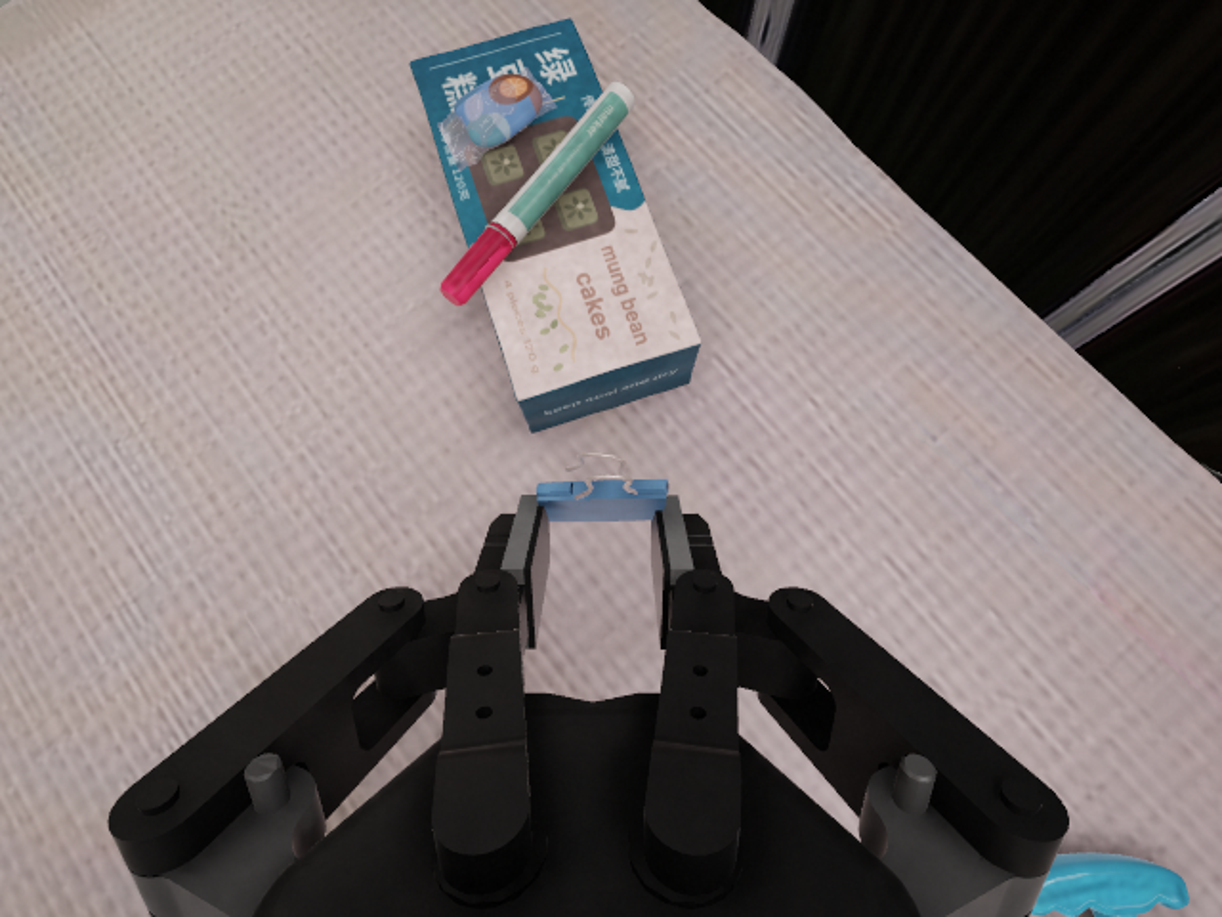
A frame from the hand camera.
Based on the photo, the length of the small blue packet near [503, 104] is estimated at 2 inches.
The distance of the small blue binder clip near [608, 497] from the small blue packet near [503, 104] is about 11 inches.
